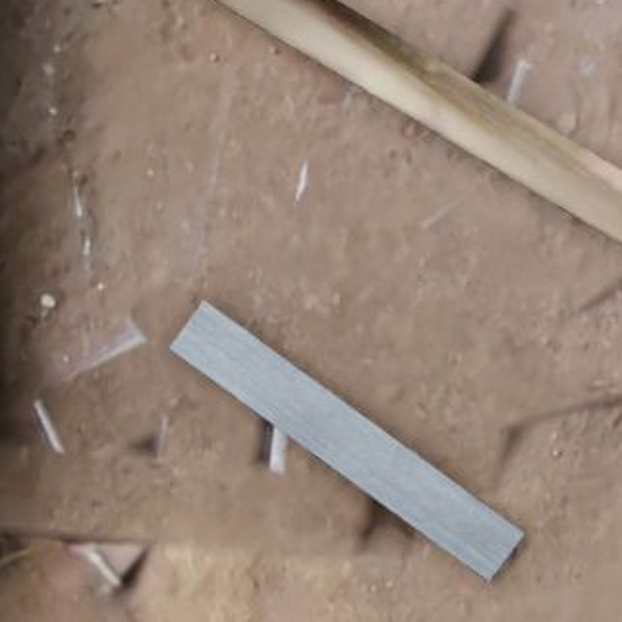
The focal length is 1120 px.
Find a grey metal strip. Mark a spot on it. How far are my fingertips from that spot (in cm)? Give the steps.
Where the fingertips would meet: pixel (210, 487), depth ≈ 9.2 cm
Grey metal strip: pixel (470, 532), depth ≈ 42.9 cm
Ahead = object depth - fingertip depth = 42.9 - 9.2 = 33.7 cm
Right of the fingertips ≈ 11.2 cm
Down from the fingertips ≈ 9.3 cm
Total distance = √(ahead² + right² + down²) = √(33.7² + 11.2² + 9.3²) = 36.7 cm
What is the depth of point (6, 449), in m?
0.44
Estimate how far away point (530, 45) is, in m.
0.43
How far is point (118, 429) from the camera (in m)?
0.44
